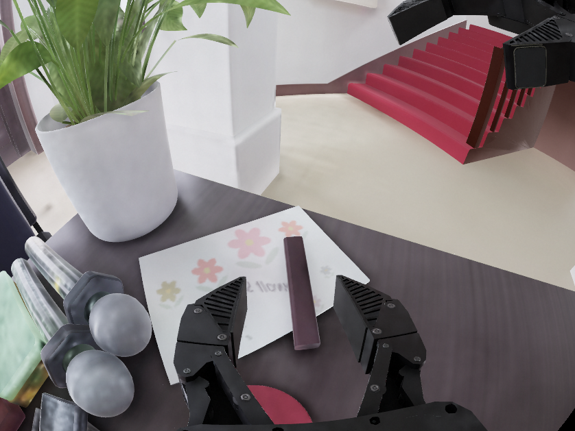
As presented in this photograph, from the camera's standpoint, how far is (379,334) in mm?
107

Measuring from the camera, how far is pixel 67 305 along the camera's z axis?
139 millimetres

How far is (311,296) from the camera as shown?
0.711 feet

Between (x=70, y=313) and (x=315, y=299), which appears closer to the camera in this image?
(x=70, y=313)

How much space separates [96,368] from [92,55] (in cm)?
29.6

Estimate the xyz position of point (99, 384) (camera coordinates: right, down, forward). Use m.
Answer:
(-0.122, 0.117, 0.110)

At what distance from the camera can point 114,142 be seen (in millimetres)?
185

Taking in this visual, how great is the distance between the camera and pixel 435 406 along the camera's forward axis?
0.047m

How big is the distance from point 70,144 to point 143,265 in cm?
14.7

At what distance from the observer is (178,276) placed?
236mm

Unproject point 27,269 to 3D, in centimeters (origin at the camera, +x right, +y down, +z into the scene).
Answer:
(-30.1, 7.1, 17.8)

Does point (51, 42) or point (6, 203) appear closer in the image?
point (51, 42)

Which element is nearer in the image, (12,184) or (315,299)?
(315,299)

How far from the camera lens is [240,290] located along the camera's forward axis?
0.499 ft

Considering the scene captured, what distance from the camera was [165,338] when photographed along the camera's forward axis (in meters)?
0.188

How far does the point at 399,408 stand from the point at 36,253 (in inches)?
14.06

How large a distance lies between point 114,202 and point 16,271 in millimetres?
169
